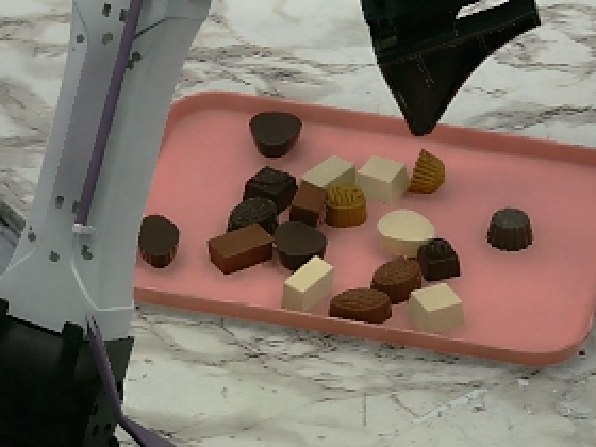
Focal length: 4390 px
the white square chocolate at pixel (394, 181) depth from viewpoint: 2.72m
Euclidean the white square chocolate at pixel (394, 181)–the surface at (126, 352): 0.40m
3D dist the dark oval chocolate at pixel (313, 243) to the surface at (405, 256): 0.06m
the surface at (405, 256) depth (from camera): 2.67m
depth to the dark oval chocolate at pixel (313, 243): 2.66m
